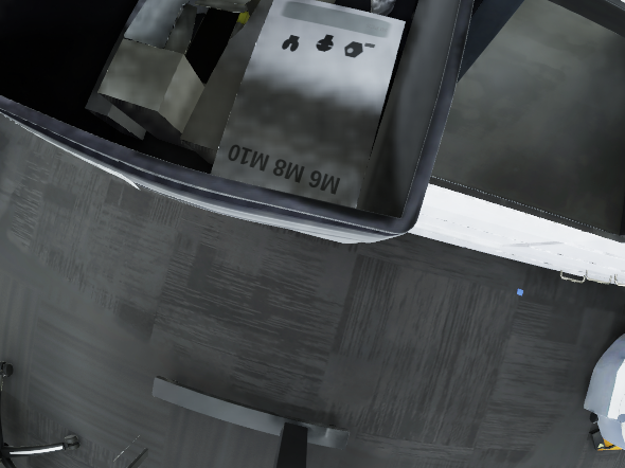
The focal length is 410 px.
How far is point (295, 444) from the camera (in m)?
1.00
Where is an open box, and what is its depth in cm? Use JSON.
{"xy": [139, 83], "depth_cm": 30.8}
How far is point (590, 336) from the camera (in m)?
1.37
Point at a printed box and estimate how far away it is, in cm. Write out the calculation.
Location: (310, 121)
Edge pixels: (242, 80), (380, 116)
Apparent size = sqrt((380 - 242)**2 + (116 - 80)**2) = 143 px
Actual size ~ 11.8 cm
Distance from the camera = focal length * actual size / apparent size = 410 * 11.8 / 143 = 33.8 cm
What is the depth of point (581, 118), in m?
0.52
